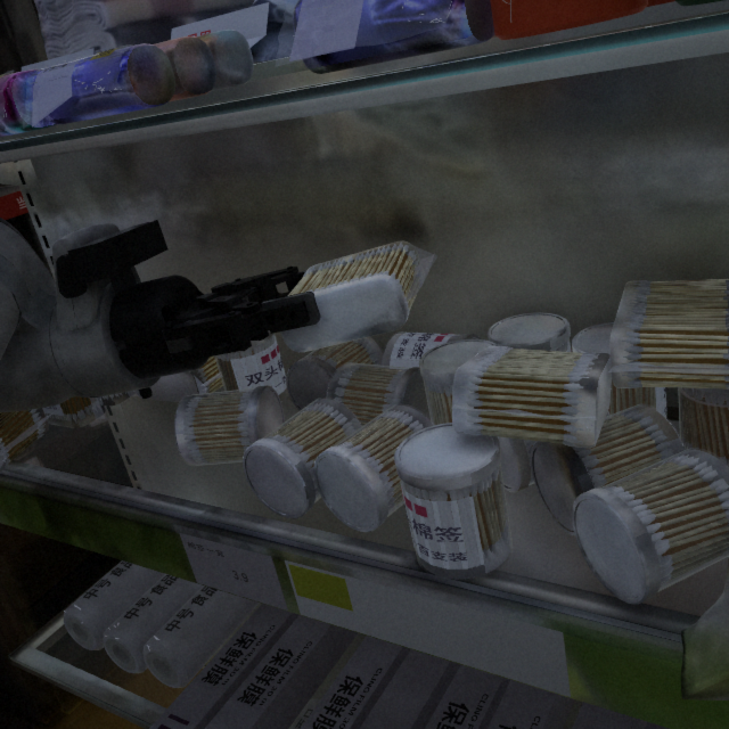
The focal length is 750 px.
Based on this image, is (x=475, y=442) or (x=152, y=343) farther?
(x=152, y=343)

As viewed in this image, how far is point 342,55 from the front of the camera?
0.411 meters

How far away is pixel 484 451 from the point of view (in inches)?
16.23

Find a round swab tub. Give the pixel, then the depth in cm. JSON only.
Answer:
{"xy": [283, 466], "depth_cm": 49.6}

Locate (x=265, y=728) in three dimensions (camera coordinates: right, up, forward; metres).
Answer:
(-0.087, -0.322, 0.666)

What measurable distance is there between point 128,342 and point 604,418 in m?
0.339

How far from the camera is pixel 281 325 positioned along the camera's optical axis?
1.667 ft

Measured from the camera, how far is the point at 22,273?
1.830 ft

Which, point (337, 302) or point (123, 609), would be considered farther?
point (123, 609)

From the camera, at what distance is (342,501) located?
0.490m

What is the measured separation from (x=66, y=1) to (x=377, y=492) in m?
0.614

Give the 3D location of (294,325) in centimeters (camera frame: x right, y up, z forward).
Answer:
(-4.7, 2.6, 50.6)

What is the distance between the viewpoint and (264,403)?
585mm

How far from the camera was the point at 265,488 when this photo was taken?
0.520m

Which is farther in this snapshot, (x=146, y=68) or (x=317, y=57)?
(x=146, y=68)

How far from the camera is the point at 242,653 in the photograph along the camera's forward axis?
0.733 m

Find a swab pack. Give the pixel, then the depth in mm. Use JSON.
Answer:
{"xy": [361, 283], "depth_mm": 495}

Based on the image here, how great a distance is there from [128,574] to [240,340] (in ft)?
1.600

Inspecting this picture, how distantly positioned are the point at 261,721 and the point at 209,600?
0.165m
